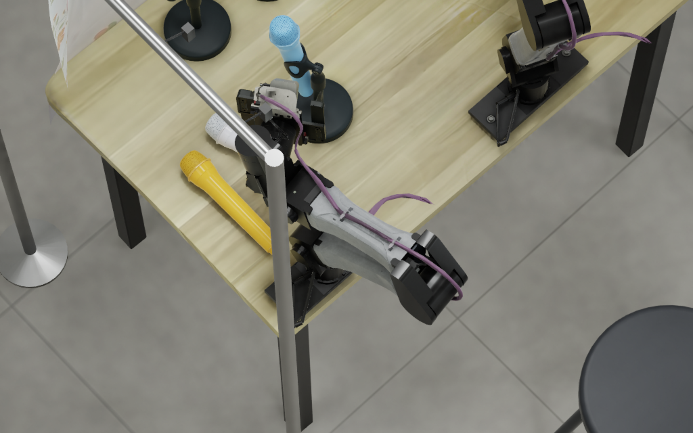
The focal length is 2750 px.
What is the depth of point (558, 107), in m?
4.589
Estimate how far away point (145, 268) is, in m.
5.269
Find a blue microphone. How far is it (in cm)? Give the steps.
Position in the image: (289, 41)
Edges: (270, 41), (299, 36)
Size in the image = sqrt((299 - 270)^2 + (41 - 36)^2) = 29 px
Actual size: about 4.6 cm
Distance = focal length * actual size / size in the image = 2750 * 4.6 / 29 = 436.2 cm
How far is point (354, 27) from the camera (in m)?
4.637
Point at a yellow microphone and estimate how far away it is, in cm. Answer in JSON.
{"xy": [213, 180], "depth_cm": 449.1}
